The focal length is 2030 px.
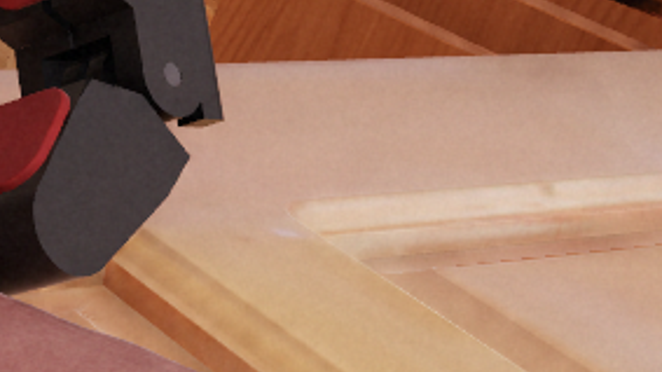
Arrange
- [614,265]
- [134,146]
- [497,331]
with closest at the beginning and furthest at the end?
[134,146] → [497,331] → [614,265]

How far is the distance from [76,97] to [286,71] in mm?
307

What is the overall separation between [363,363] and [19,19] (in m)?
0.12

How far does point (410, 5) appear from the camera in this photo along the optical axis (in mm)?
2314

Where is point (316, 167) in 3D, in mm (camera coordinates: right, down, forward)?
(-5, -6, 667)

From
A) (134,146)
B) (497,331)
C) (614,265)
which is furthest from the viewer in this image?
(614,265)

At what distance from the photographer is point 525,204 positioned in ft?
2.25

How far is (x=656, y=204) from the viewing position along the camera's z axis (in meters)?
0.72

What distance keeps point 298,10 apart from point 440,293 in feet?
5.42

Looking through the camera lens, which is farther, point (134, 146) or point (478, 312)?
point (478, 312)

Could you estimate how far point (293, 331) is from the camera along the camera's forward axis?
53.6 centimetres

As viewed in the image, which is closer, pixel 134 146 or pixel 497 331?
pixel 134 146

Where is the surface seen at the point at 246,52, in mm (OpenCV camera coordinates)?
(-95, -151, 2294)

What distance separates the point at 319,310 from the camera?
55.3cm

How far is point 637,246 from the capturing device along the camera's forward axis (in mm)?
683

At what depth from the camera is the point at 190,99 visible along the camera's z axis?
489 mm

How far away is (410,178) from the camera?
67.4cm

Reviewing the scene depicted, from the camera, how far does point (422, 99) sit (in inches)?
30.08

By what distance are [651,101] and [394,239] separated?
0.21 meters

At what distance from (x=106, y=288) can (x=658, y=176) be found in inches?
9.44

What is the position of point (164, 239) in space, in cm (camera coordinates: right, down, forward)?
(-4.7, 1.5, 58.1)

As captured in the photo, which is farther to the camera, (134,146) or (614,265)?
(614,265)

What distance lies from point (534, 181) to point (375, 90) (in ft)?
0.30
